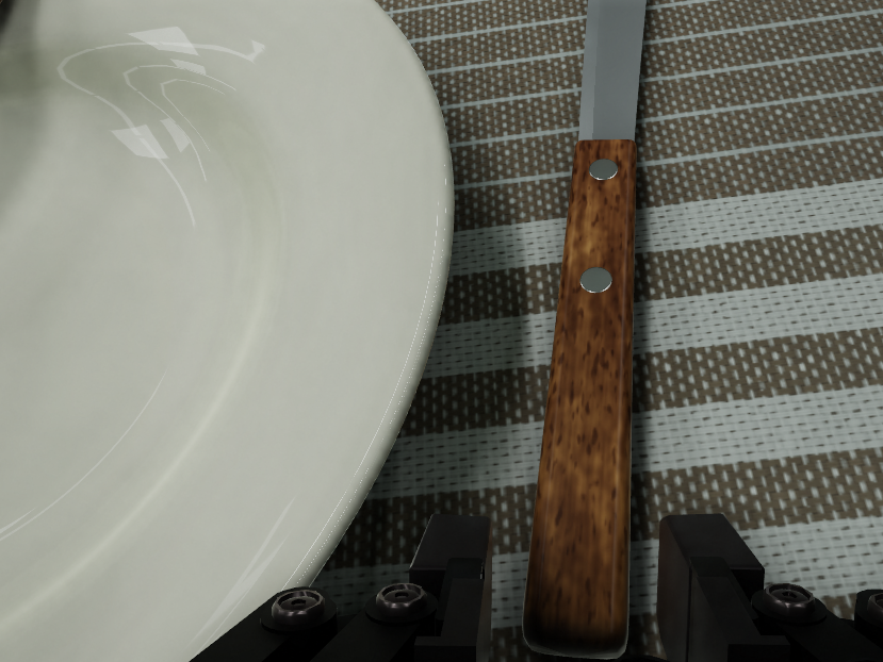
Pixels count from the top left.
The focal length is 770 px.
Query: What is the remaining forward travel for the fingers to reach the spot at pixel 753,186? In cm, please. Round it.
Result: 6 centimetres
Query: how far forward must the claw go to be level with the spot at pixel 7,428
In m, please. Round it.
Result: 0.04 metres
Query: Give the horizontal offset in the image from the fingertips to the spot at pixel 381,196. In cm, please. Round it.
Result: Left by 3 centimetres
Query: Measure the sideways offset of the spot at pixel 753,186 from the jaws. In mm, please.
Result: Right by 40 millimetres
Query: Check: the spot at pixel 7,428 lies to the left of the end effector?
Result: Yes
